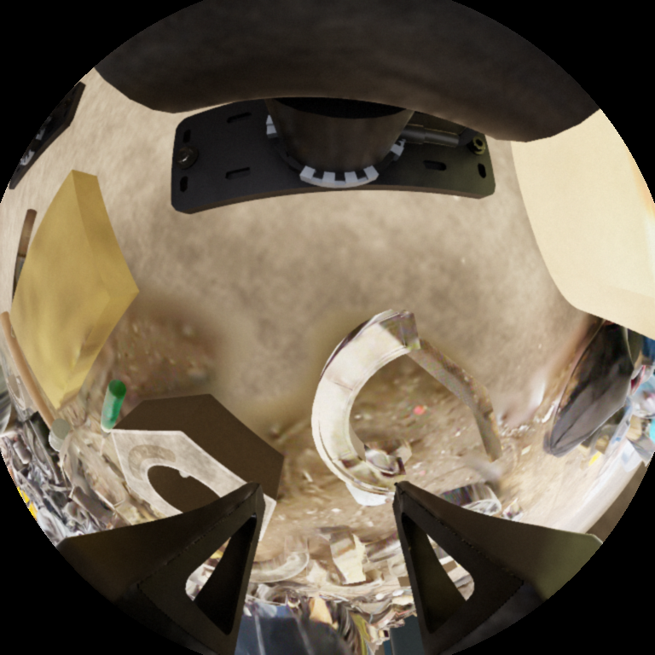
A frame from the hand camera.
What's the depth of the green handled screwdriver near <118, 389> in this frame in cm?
14.2 centimetres
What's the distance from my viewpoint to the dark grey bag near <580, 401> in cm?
14.4 centimetres
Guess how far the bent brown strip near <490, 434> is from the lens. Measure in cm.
16.4 centimetres
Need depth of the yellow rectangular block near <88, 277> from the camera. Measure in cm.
10.0 centimetres
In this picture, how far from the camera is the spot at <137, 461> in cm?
11.9 centimetres
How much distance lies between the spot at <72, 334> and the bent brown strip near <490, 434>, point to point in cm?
35.4 centimetres
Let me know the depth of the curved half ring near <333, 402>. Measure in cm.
13.1 centimetres
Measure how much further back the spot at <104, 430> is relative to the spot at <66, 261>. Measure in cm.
5.4 centimetres
